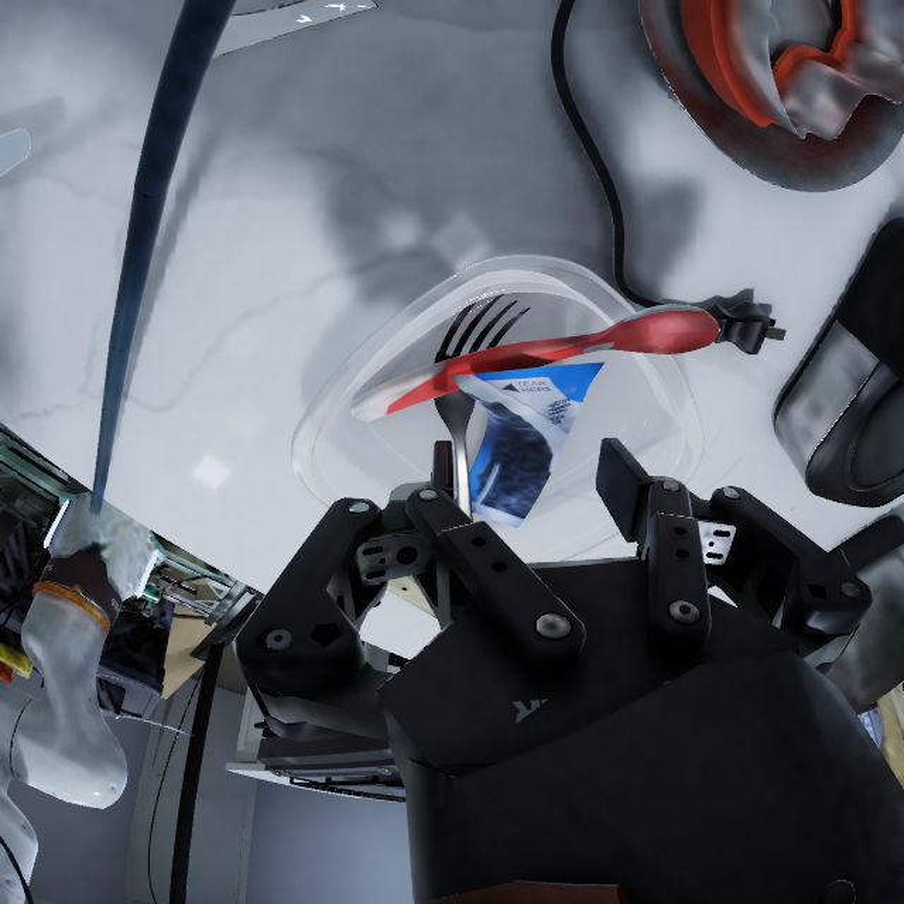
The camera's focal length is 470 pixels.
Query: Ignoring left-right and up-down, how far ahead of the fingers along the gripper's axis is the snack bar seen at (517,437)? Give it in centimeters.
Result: In the pointing direction, the distance still to close between the jaws and the snack bar seen at (517,437) is 4.1 cm.
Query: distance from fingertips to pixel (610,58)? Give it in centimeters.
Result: Measured from the fingertips, pixel (610,58) is 15.6 cm away.
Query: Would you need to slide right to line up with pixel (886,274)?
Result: Yes
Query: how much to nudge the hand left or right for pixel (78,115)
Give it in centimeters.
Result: The lateral shift required before the jaws line up with pixel (78,115) is 18.5 cm left.
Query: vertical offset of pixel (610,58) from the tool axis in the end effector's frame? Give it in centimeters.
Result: The gripper's vertical error to pixel (610,58), expressed in its own frame, is 15.3 cm up.
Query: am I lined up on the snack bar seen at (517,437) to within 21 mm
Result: Yes
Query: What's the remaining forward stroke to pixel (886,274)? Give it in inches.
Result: The along-axis distance from the fingertips to pixel (886,274) works out to 0.3 in.
